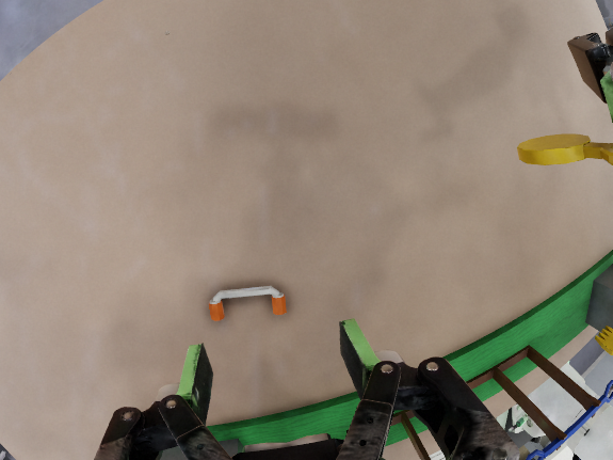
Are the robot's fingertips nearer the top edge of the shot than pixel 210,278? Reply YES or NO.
NO
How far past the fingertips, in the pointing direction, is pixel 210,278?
0.063 metres
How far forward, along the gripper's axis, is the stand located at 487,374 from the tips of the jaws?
0.032 metres
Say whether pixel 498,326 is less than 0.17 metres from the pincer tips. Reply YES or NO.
NO
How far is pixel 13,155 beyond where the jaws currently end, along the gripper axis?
0.075 metres
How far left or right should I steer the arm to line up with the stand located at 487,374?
0.235 metres right
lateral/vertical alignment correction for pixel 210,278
0.040 metres left, then 0.011 metres up
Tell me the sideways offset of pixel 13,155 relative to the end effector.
0.215 metres left
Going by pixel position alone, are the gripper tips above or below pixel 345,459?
above
